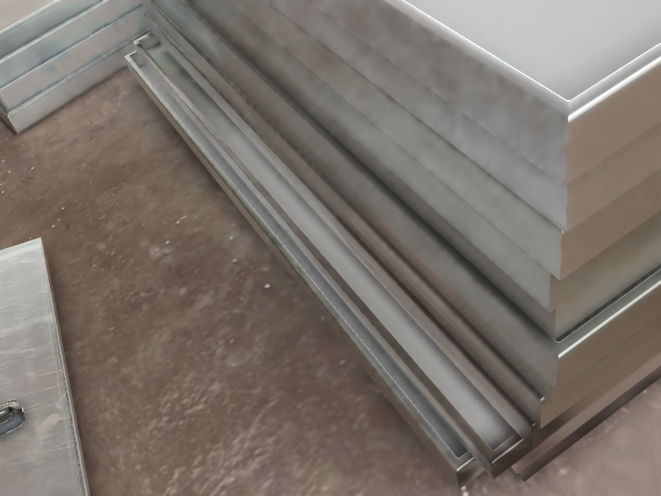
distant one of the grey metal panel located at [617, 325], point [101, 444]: point [101, 444]
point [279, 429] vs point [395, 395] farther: point [279, 429]
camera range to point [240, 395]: 56 centimeters
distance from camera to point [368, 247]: 48 centimeters
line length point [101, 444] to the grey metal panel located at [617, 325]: 42 centimeters
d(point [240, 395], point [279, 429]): 5 centimeters
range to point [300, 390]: 55 centimeters
